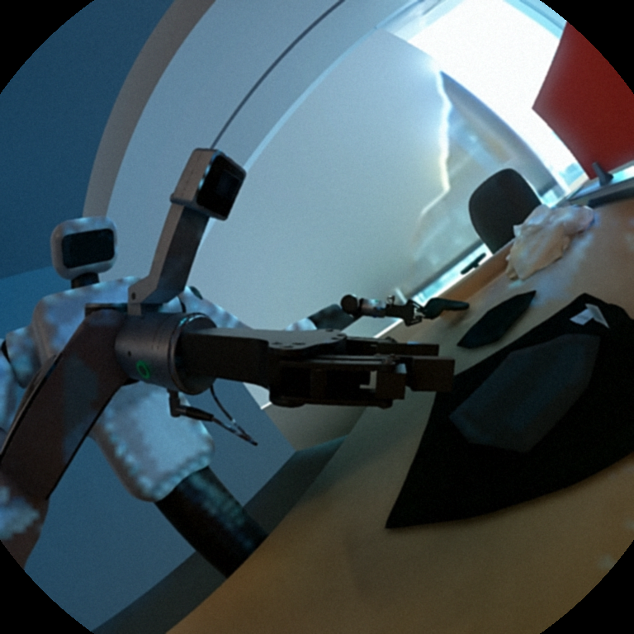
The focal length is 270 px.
Q1. So how far away from us is the point at 555,376 in this picture?
A1. Roughly 19.6 cm.

Q2. Quick one: depth of the point at 107,298?
A2. I'd estimate 36.2 cm.

Q3. Estimate depth: the dark grey polygonal sheet @ 508,405.
A3. It's about 22.8 cm away.

Q4. How much distance lies between the point at 189,222 and the dark grey polygonal sheet @ 508,405, point to point?
A4. Estimated: 34.6 cm.

Q5. How far from the camera would you say the point at 223,541 is?
A5. The point at 223,541 sits about 30.1 cm away.

Q6. For the point at 493,421 and the point at 134,440, which is farther from the camera?
A6. The point at 134,440 lies farther out.

